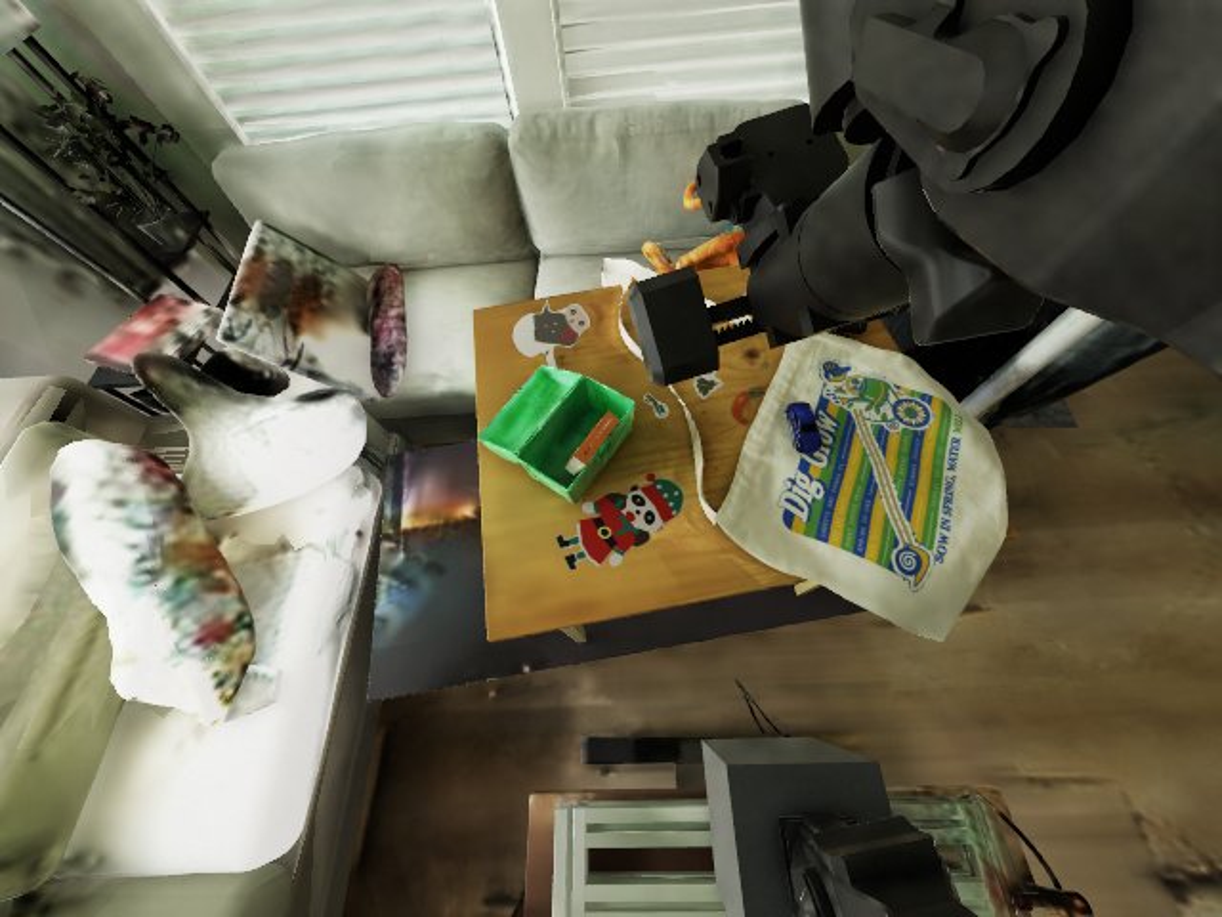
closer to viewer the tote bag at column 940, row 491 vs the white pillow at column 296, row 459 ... the tote bag
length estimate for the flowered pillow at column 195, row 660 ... 66.8 cm
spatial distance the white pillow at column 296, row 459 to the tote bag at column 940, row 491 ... 129.2 cm
